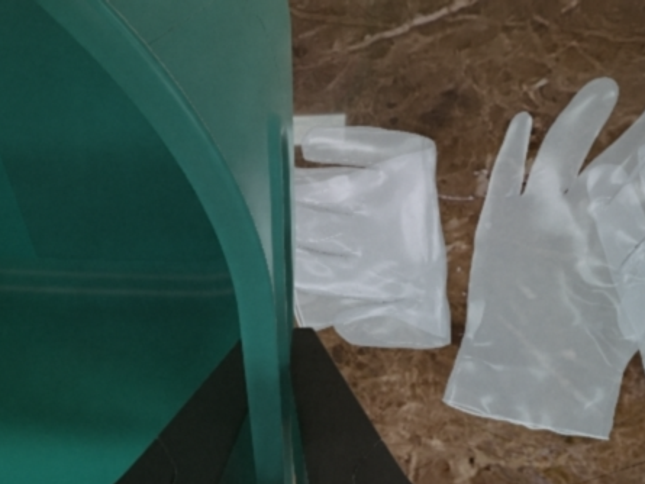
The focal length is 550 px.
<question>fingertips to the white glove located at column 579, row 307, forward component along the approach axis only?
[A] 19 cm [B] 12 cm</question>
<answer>A</answer>
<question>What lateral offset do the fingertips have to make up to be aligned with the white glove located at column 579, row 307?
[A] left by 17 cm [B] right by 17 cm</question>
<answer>B</answer>
